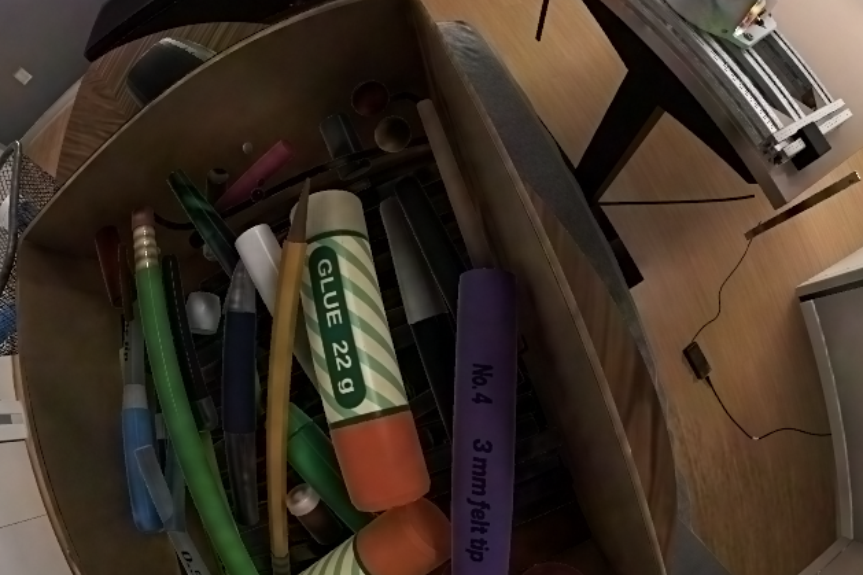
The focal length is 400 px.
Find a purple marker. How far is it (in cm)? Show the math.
Pixel: (489, 461)
Edges: (451, 469), (514, 471)
Size in the image = sqrt((514 - 451)^2 + (471 - 469)^2) = 63 px
True size ≈ 1.8 cm
Distance from the camera = focal length * true size / size in the image = 400 * 1.8 / 63 = 11.4 cm
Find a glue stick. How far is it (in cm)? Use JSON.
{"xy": [340, 280], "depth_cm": 11.5}
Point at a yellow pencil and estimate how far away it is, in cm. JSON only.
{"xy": [276, 395], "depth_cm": 11.5}
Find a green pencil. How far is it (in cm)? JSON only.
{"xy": [166, 390], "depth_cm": 11.4}
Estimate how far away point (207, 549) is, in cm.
15.5
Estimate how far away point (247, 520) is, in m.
0.13
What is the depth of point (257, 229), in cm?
12.2
